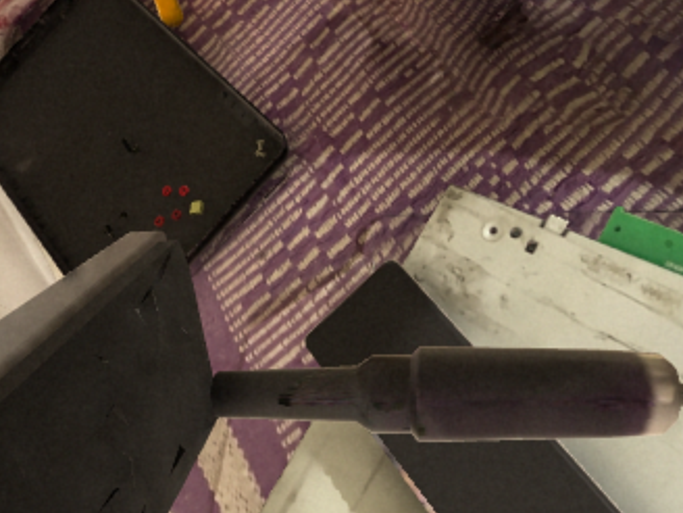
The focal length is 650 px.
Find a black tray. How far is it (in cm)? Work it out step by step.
Position in the image: (98, 32)
Edge pixels: (32, 231), (196, 52)
Apparent size = √((196 − 32)² + (231 − 52)²) = 243 px
True size ≈ 12.3 cm
Distance from the camera = focal length × true size ÷ apparent size = 650 × 12.3 ÷ 243 = 32.9 cm
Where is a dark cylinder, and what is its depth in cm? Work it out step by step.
Position in the image: (602, 384)
Edge pixels: (452, 346), (452, 442)
Apparent size = 442 − 346 = 96 px
True size ≈ 1.2 cm
Distance from the camera = focal length × true size ÷ apparent size = 650 × 1.2 ÷ 96 = 8.1 cm
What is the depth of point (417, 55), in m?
0.291
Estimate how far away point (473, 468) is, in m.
0.167
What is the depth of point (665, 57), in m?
0.252
